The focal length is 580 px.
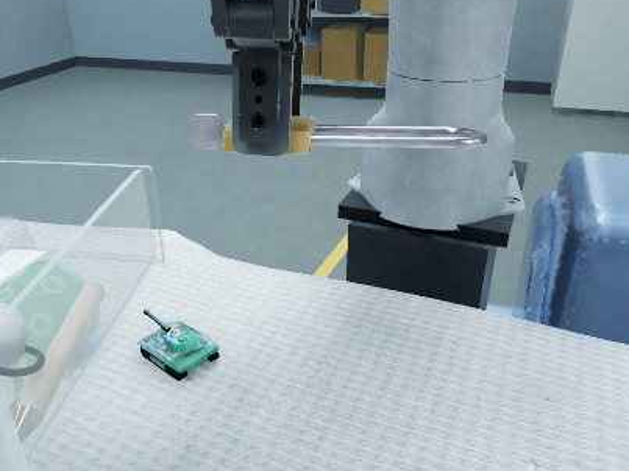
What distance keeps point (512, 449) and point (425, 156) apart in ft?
0.959

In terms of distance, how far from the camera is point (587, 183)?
0.634 metres

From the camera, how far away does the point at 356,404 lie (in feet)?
1.242

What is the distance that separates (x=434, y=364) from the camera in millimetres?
414

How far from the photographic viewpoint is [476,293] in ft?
1.939

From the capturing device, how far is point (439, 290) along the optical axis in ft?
1.987

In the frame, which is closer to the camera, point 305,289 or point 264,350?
point 264,350

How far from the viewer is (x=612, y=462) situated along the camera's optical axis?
1.121 ft

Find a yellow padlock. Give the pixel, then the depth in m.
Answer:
(366, 138), 0.231 m

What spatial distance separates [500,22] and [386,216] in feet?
0.666

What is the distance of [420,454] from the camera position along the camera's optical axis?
344 millimetres

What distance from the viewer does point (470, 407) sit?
0.378 metres

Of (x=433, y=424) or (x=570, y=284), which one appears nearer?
(x=433, y=424)

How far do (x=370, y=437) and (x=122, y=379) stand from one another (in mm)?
171

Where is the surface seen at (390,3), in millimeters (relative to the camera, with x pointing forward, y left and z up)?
(542, -69, 212)

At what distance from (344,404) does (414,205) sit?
257mm

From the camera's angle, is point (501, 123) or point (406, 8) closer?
point (406, 8)

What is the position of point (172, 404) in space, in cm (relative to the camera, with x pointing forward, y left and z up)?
(37.1, 9.2, -10.9)
